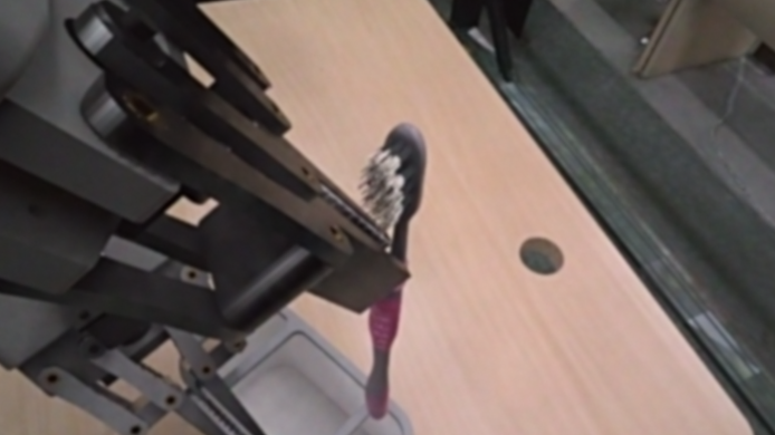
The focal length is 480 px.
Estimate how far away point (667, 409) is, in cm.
43.3
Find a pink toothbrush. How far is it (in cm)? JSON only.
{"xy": [403, 153], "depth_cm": 12.7}
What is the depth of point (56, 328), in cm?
21.5
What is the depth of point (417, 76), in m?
0.646
